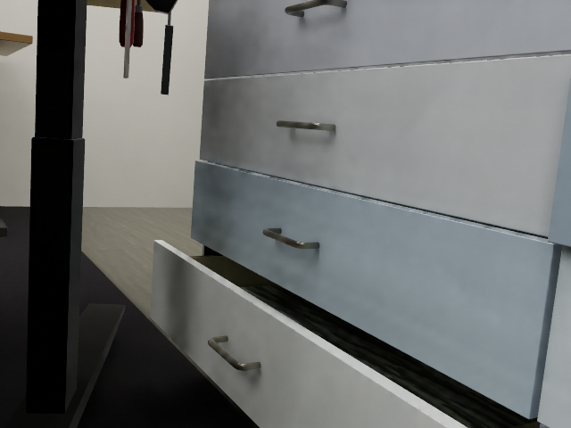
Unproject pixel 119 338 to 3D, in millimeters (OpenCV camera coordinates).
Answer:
(-359, 270, 1335)

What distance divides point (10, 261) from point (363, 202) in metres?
1.562

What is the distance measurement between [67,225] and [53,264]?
0.054 meters

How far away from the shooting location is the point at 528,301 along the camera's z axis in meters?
0.493

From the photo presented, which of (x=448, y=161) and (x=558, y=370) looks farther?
(x=448, y=161)

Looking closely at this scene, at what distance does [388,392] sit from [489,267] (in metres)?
0.139

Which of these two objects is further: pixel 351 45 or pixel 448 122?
pixel 351 45

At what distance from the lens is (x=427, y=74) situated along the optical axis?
606 mm

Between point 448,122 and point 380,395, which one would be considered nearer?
point 380,395

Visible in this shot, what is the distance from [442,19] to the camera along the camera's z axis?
0.588 m

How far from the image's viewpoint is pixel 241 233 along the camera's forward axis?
37.56 inches

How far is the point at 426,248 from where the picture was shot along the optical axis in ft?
1.956

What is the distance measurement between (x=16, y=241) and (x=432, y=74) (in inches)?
77.78

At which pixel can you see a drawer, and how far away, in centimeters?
(405, 144), 63.4 centimeters

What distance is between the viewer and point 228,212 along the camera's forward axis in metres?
0.994

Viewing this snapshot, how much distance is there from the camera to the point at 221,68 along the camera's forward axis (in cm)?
103.9

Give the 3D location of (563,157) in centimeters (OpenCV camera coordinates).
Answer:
(20.3, -4.1, 45.0)

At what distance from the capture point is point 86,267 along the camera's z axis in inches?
75.41
